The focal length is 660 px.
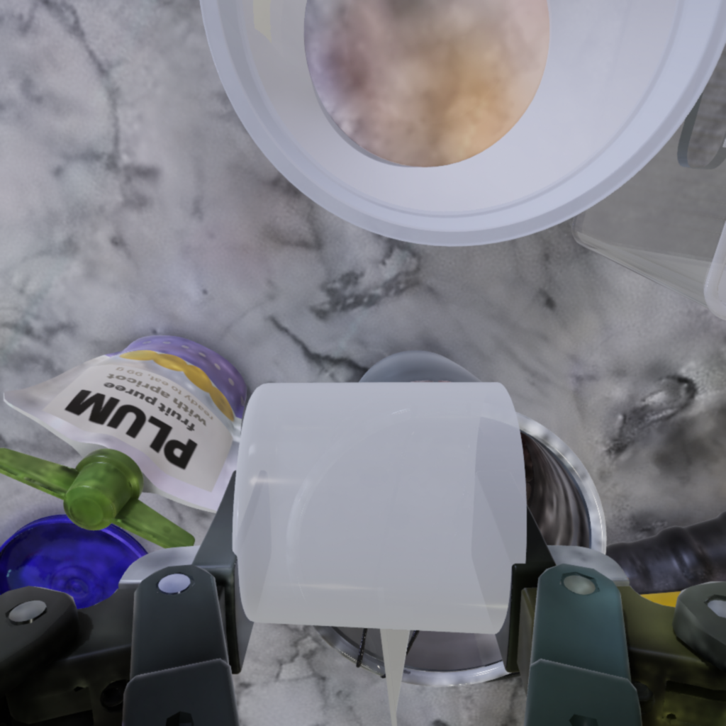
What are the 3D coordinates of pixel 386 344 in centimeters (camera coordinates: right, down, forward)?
(1.1, -0.8, 30.9)

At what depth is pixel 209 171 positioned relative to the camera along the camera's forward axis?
0.933 feet

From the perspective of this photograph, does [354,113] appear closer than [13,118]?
Yes

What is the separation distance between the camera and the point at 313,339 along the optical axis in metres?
0.308

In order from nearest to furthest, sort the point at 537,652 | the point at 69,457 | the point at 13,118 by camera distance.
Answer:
the point at 537,652
the point at 13,118
the point at 69,457

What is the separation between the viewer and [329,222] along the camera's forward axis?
291mm

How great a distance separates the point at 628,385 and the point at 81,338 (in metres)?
0.260

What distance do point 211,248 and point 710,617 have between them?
251mm

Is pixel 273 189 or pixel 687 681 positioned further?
pixel 273 189

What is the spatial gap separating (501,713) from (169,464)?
0.883 feet

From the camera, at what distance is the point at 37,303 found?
301mm

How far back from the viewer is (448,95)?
24.5 centimetres

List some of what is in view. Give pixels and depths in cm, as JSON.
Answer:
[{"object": "fruit puree squeeze pouch", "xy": [156, 400], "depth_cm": 24.1}]

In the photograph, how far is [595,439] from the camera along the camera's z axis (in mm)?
325

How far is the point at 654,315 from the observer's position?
12.06 inches

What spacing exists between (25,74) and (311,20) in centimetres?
12.6

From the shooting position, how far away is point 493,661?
21.6 cm

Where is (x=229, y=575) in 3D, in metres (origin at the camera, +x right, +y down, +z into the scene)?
(-0.021, 0.034, 0.104)
